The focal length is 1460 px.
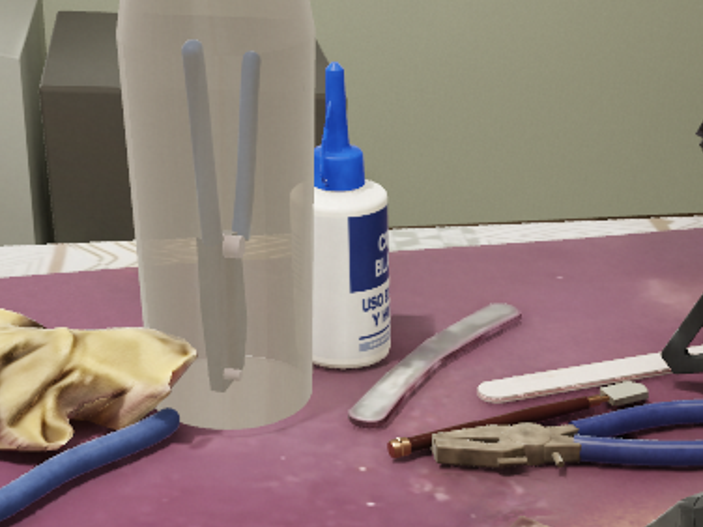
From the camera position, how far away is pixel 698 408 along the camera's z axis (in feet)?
2.57

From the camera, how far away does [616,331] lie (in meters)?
0.90

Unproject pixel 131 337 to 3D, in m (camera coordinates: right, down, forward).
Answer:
(-0.115, 0.039, 0.766)

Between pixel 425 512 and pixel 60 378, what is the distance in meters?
0.20

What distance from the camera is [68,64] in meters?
2.06

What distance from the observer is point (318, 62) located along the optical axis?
2.17 metres

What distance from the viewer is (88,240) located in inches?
79.56

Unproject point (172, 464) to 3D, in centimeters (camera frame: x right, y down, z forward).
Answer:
(-9.1, 10.2, 74.8)

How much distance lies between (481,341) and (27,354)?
10.99 inches

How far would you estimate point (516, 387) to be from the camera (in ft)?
2.69

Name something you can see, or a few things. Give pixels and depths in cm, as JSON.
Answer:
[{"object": "grey curved file", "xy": [382, 393], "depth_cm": 81.1}, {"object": "white nail file", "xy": [631, 372], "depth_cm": 83.7}, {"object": "tall translucent container", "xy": [200, 105], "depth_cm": 70.5}, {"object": "blue handled pliers", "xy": [494, 451], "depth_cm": 73.8}]

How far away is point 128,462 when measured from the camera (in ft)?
2.46

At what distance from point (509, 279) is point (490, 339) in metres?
0.10

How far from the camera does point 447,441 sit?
2.444 feet

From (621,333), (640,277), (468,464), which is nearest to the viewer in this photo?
(468,464)

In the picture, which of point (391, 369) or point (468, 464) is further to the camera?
point (391, 369)

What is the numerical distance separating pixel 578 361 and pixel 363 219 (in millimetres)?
157

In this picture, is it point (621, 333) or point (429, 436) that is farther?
point (621, 333)
